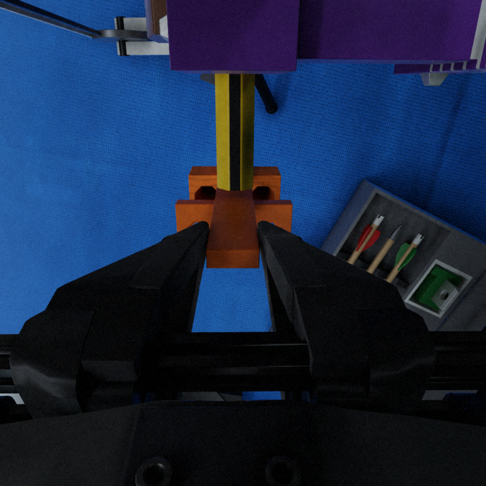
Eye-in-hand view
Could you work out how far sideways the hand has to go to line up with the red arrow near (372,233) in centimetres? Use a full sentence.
The left/right gap between the gripper fingers and the red arrow near (372,233) measures 15.2 cm to the right.
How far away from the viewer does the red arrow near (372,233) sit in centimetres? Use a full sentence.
Looking through the camera, the red arrow near (372,233) is about 43.3 cm away.
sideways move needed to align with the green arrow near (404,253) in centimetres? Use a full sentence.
The side-to-side move that centers the gripper on the green arrow near (404,253) is 19.3 cm to the right.
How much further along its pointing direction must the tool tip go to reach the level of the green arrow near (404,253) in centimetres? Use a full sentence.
Along where the gripper points, the separation between its tips and the green arrow near (404,253) is 20.9 cm.
